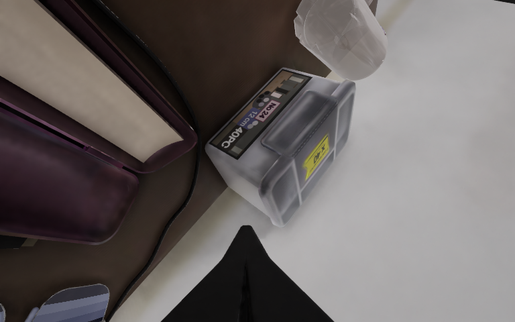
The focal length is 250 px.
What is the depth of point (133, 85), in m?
0.140
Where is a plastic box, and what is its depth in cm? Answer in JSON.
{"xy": [283, 170], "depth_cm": 19.0}
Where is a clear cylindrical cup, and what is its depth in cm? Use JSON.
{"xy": [347, 31], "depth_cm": 21.9}
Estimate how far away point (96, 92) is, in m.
0.128
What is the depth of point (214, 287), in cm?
6.2
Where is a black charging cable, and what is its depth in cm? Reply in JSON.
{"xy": [113, 18], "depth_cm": 13.1}
